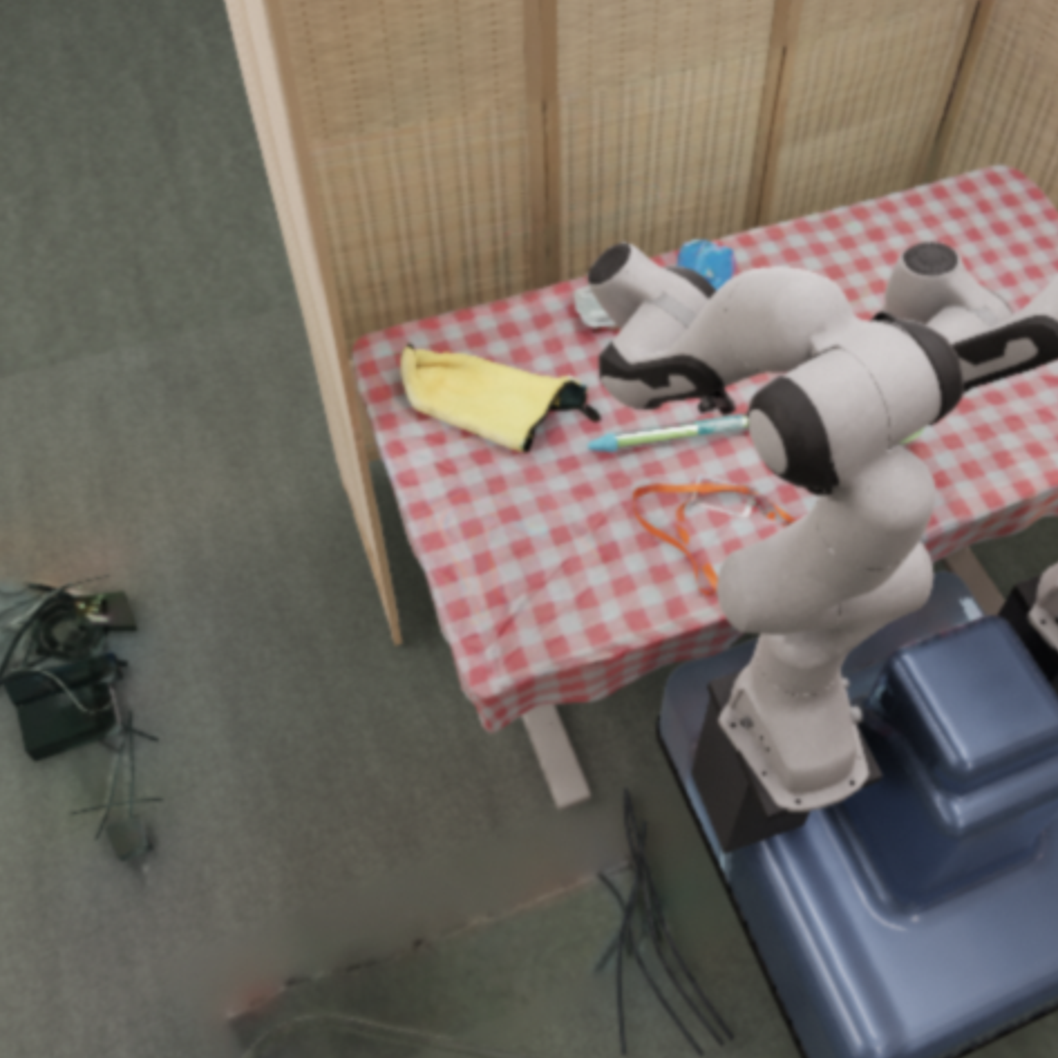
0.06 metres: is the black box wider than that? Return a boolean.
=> true
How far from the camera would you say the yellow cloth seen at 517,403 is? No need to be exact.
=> 2.0 metres
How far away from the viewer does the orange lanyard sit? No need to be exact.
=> 1.9 metres
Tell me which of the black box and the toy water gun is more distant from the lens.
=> the black box
